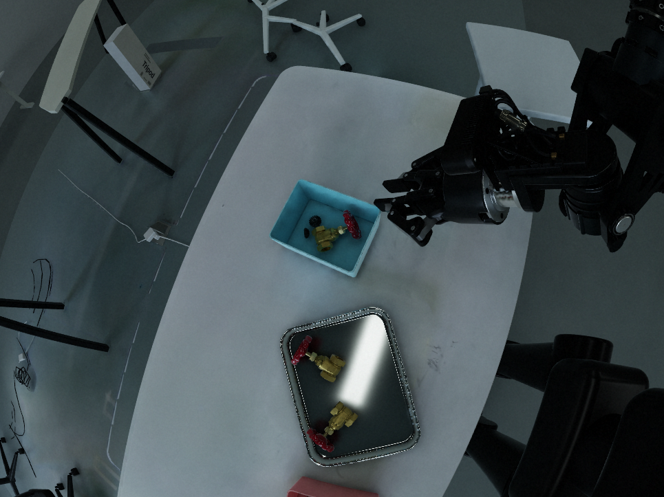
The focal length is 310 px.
What depth does the camera see the white chair located at <297, 25> at? (Unit: metres) Digits only.
1.65
Distance from point <320, 424> to the white chair located at <297, 25>? (Unit: metres) Digits only.
2.11
Assess if point <484, 460> is at a larger distance from the camera than point <111, 362>.
nope
Could you estimate how far the brass valve located at <321, 238> is from the camera? (Unit: metres) Digits only.
0.49
